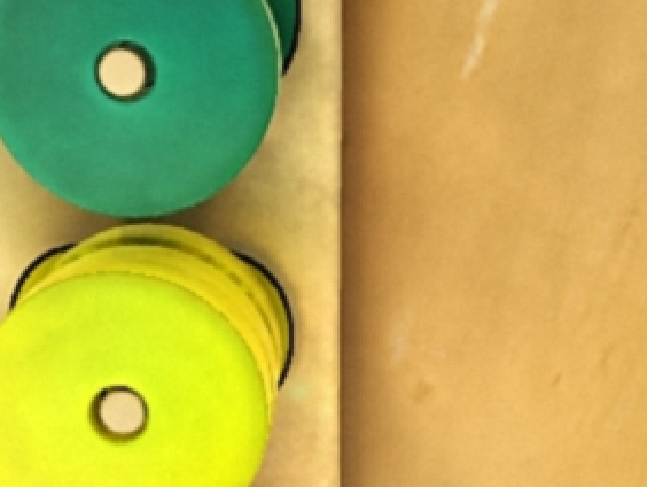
Query: What's the camera depth reading for pixel x=33, y=67? Round it.
Result: approximately 19 cm
Query: What's the camera depth reading for the green disc seen at x=65, y=5? Round it.
Result: approximately 19 cm
Query: What's the camera depth reading for pixel x=391, y=389? Round it.
Result: approximately 23 cm
Query: What's the camera depth reading for the yellow disc seen at x=186, y=458? Round it.
Result: approximately 19 cm
Query: What's the camera depth reading for the yellow cylinder seen at x=209, y=249? Round it.
Result: approximately 21 cm
